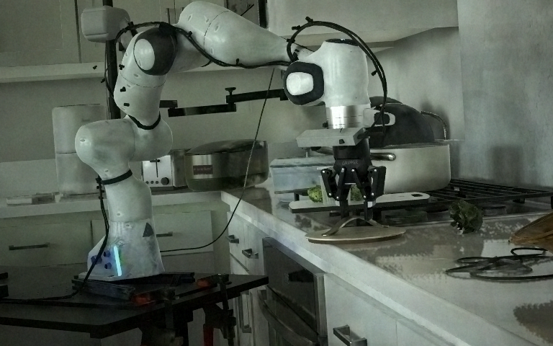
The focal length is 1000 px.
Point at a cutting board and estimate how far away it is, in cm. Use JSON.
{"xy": [392, 202], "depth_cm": 209.7}
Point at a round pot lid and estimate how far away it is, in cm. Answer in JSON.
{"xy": [372, 234], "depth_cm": 192.2}
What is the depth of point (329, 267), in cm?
211.7
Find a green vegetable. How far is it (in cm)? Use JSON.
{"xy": [471, 224], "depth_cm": 194.5}
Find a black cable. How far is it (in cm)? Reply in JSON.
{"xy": [501, 262], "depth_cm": 150.4}
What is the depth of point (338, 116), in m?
1.934
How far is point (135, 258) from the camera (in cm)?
242.3
